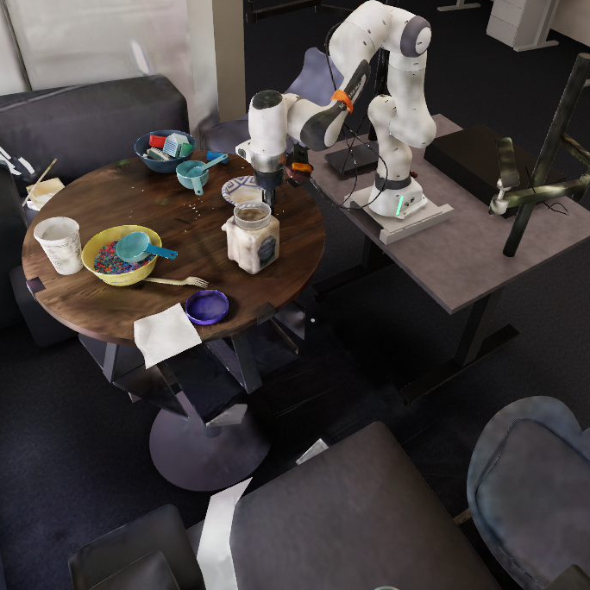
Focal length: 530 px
<question>Tell me which of the white paper near <160, 327> and pixel <79, 389> is more distant from the lens.</question>
<answer>Pixel <79, 389></answer>
<question>Looking at this photo, is the cup near <54, 243> or pixel <422, 129> farther from where the picture was taken?</question>
<answer>Pixel <422, 129></answer>
<question>What is the distance between the camera and pixel <78, 197>? (in m)</question>
<answer>Approx. 1.54 meters</answer>
